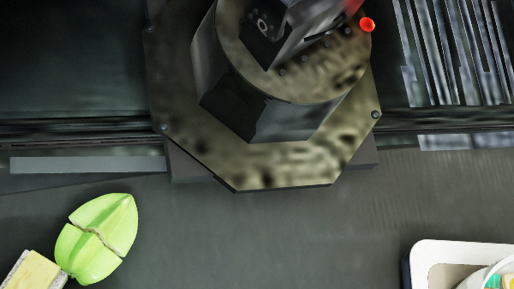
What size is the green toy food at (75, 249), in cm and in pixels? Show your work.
Real size ≈ 4.7 cm
Edges: (59, 234), (105, 277)
Size in pixels = √((105 − 59)² + (277 − 234)²) = 63 px
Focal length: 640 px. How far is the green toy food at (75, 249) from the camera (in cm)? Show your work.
Depth = focal length × real size ÷ size in pixels = 640 × 4.7 ÷ 63 = 47.7 cm
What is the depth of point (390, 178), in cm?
58.6
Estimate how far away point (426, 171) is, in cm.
59.8
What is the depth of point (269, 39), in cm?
43.3
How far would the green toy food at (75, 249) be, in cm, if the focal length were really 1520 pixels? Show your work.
Depth = focal length × real size ÷ size in pixels = 1520 × 4.7 ÷ 63 = 113.4 cm
